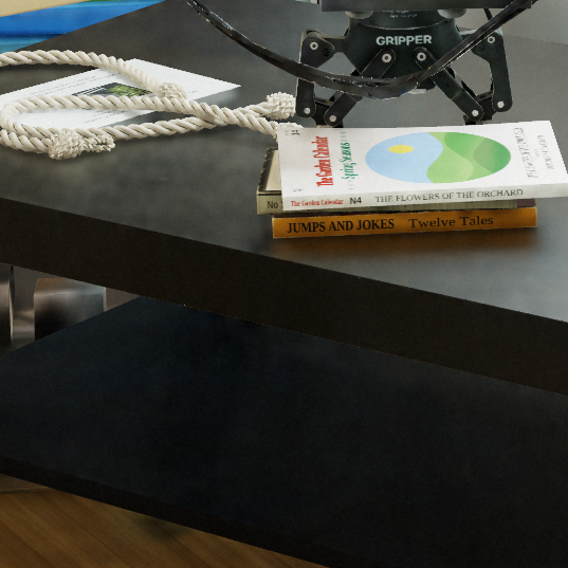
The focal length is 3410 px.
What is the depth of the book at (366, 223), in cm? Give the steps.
Real size ≈ 18.0 cm
Edges: (273, 229), (537, 212)
Apparent size = √((537 - 273)² + (229 - 212)²) = 265 px
Distance = focal length · real size / apparent size = 3410 · 18.0 / 265 = 231.6 cm
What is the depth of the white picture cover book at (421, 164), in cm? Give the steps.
Real size ≈ 19.3 cm
Edges: (279, 168), (563, 161)
Apparent size = √((563 - 279)² + (168 - 161)²) = 284 px
Distance = focal length · real size / apparent size = 3410 · 19.3 / 284 = 231.7 cm
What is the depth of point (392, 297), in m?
2.23
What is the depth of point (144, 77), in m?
2.68
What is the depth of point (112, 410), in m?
2.66
